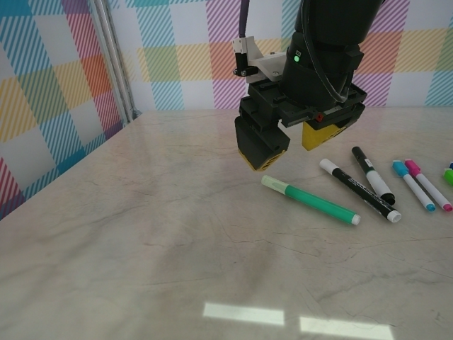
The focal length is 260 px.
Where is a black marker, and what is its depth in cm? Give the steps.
Pixel: (365, 193)
Edge pixels: (333, 170), (399, 220)
Size in pixels = sqrt((399 - 333)**2 + (220 - 170)**2) = 83 px
Actual size ~ 10.9 cm
Depth = focal length * actual size / size in pixels = 260 * 10.9 / 83 = 34.1 cm
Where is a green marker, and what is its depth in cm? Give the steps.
Pixel: (336, 211)
Edge pixels: (286, 187), (359, 221)
Size in pixels = sqrt((359 - 286)**2 + (221 - 187)**2) = 81 px
Actual size ~ 9.8 cm
Depth = focal length * actual size / size in pixels = 260 * 9.8 / 81 = 31.5 cm
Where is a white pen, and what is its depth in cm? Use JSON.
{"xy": [428, 202], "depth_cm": 32.2}
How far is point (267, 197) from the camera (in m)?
0.371
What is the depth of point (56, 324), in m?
0.235
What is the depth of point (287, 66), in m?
0.233
